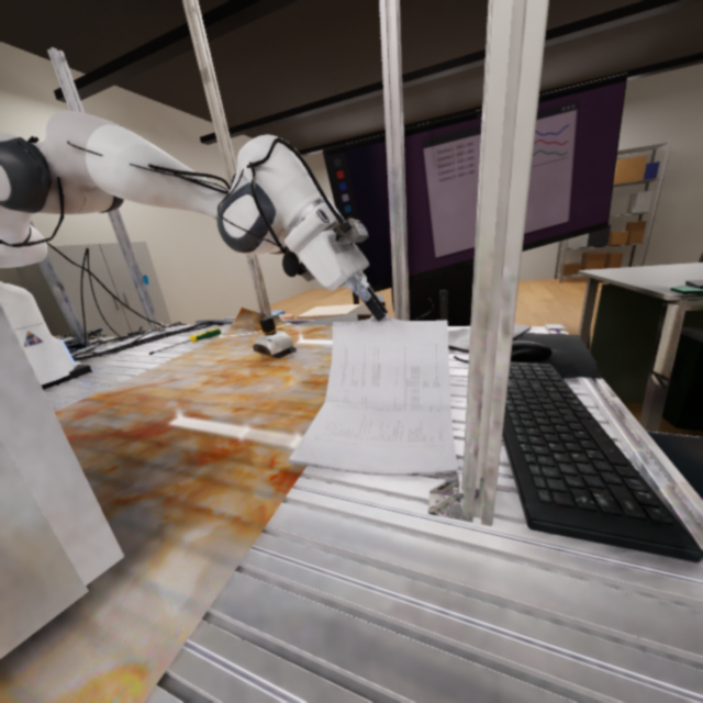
Operator: How far away does the black keyboard at (543,423) sit from the point where this was shot (cm)? Roughly is fine. Digits only.
Robot: 40
Operator: In terms of distance from the camera, by what margin does the printed paper sheet at (386,358) exceed the spot at pixel (11,644) (cm)? Roughly is fine. Digits only.
Robot: 33
Operator: Please tell me the depth of the spot at pixel (616,312) as seen from the camera. Give it in cm. Roughly is fine. Digits only.
Robot: 154
Operator: How far does the black keyboard at (543,423) sit from the spot at pixel (11,644) (cm)? Roughly is fine. Digits only.
Robot: 54
Operator: Estimate depth: the silver half-cylinder block at (271,348). Give it in cm. Roughly is fine. Digits only.
Robot: 76
Operator: Less than 15 centimetres from the camera: is that where the spot at pixel (240,539) is? Answer yes or no.
Robot: No.
